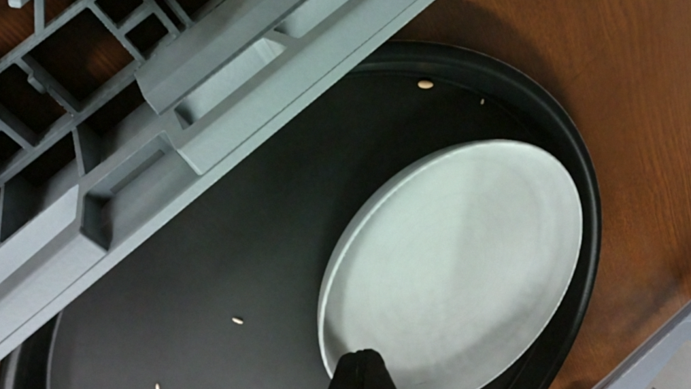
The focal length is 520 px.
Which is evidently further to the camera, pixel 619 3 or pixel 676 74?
pixel 676 74

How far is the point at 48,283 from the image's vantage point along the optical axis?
0.124m

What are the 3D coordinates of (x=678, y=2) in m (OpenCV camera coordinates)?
(0.211, -0.122, 0.325)

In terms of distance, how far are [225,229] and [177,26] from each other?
95mm

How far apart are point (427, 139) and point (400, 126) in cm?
1.9

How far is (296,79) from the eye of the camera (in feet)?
0.427

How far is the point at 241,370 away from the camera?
28.6cm

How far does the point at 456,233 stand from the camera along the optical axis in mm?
312

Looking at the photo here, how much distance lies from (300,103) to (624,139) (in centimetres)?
30.3

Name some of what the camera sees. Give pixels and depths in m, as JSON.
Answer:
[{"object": "grey dishwasher rack", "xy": [111, 190], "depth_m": 0.144}, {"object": "light grey plate", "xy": [443, 228], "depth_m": 0.306}]

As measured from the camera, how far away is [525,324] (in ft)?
1.189

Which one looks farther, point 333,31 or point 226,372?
point 226,372

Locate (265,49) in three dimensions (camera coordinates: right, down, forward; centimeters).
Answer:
(-2.5, -4.6, 16.1)

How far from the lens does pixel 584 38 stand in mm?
303

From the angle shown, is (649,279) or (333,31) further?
(649,279)

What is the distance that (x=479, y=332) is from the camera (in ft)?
1.181

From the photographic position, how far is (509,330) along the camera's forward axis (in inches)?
14.38

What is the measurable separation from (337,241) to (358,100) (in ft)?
0.254
